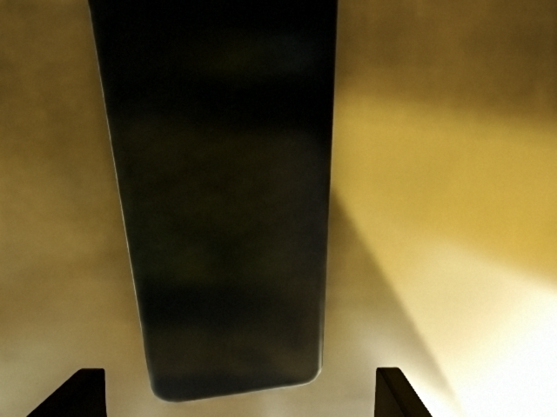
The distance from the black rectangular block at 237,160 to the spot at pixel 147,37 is 0.033 m.
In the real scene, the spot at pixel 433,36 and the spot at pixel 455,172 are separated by 0.054 m, point to point.
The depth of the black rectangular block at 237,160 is 0.048 m.
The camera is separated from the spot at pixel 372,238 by 0.081 m.
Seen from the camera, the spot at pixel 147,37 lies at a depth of 0.041 m.
